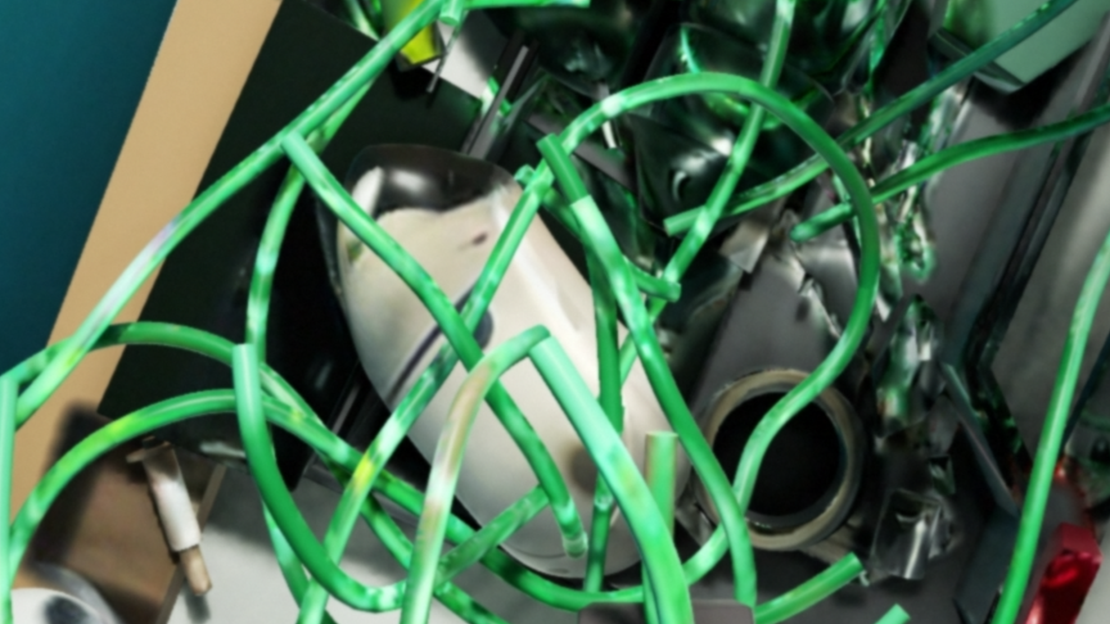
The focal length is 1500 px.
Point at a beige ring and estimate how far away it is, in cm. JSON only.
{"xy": [854, 444], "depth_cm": 41.1}
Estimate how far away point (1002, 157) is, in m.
0.442
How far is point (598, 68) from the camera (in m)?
0.413
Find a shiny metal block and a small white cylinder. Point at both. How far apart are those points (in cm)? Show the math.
Shiny metal block: at (907, 510), depth ≈ 42.5 cm
Small white cylinder: at (170, 505), depth ≈ 43.3 cm
Gap across the image ≈ 21.1 cm
Depth gap = 43.3 - 42.5 = 0.8 cm
Total distance = √(gap across the image² + depth gap²) = √(21.1² + 0.8²) = 21.1 cm
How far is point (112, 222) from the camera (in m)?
0.449
